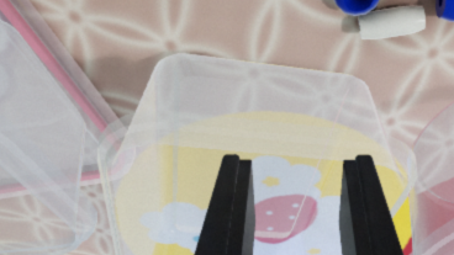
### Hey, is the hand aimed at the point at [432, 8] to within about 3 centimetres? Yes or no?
no

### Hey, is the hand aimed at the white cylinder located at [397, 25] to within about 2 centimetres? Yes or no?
no

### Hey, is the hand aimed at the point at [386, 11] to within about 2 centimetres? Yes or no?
no

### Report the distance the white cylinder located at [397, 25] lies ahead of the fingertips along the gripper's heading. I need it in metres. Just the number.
0.073

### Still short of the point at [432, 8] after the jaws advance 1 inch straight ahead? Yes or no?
yes

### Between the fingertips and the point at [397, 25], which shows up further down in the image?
the fingertips

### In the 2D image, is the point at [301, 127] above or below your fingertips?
above

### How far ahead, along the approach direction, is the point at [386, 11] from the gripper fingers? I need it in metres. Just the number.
0.077

